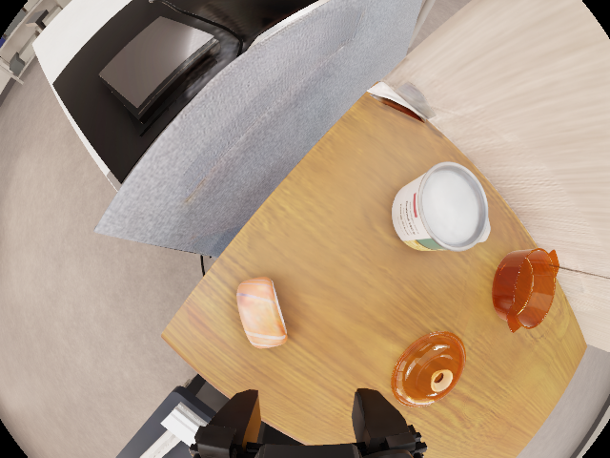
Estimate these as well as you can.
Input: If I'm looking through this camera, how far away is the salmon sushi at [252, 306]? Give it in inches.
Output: 6.7
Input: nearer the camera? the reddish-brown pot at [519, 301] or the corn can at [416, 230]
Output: corn can
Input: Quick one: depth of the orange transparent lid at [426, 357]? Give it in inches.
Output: 7.3
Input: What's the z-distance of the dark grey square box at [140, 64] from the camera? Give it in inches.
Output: 7.5
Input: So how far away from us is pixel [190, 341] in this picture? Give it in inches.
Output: 7.8
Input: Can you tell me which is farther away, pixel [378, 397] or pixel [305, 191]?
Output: pixel [305, 191]
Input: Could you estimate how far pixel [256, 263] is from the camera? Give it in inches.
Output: 8.1
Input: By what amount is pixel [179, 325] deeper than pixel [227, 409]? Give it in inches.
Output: 4.2
